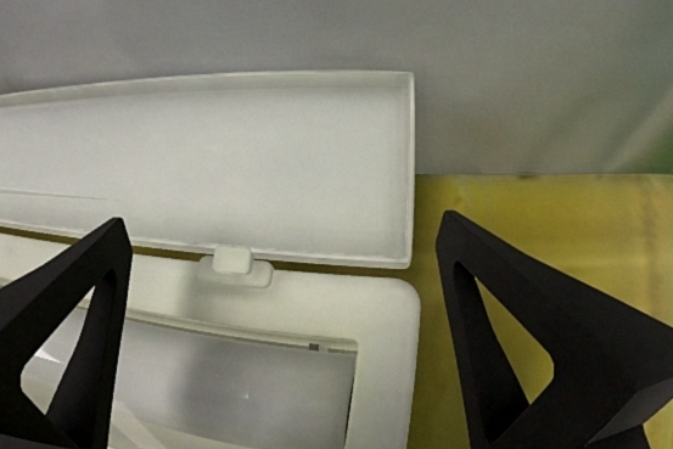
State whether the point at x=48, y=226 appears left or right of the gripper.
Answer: Left
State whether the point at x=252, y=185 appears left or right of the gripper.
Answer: Left
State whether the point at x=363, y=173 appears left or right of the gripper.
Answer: Right
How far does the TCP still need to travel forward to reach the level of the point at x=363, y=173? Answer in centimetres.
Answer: 3.9 centimetres
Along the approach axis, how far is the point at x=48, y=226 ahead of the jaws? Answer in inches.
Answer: 1.4 inches
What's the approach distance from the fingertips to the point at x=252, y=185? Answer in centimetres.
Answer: 4.4 centimetres
